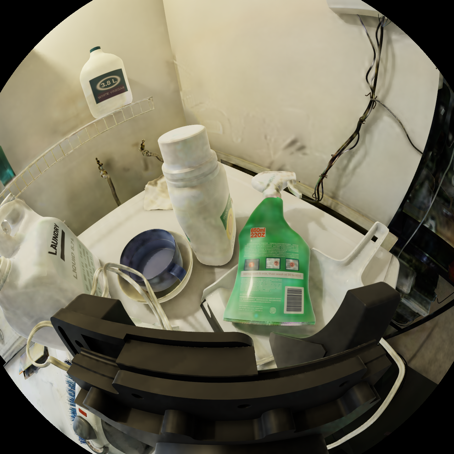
Q1. How far is it, along the gripper's heading, from the fingertips to the white bottle at 211,239?
[a] 26 centimeters [b] 85 centimeters [c] 47 centimeters [d] 14 centimeters
A1. d

Q2. Does the end effector need a leftward or rightward shift to align with the white bottle at 211,239?
[a] left [b] right
A2. a

Q3. How far does the green spray bottle at 262,273 sit from the gripper fingertips?
[a] 3 centimeters [b] 10 centimeters [c] 6 centimeters [d] 18 centimeters
A3. b

Q4. Where's the surface at 349,172 relative to the claw, left or right?
[a] right [b] left
A4. a

Q5. What forward distance along the gripper's axis separates the fingertips from the surface at 100,250?
[a] 14 centimeters [b] 26 centimeters
A5. b

Q6. With 20 centimeters more along my pointing direction, would I still be short of the surface at 349,172?
[a] No [b] Yes
A6. b

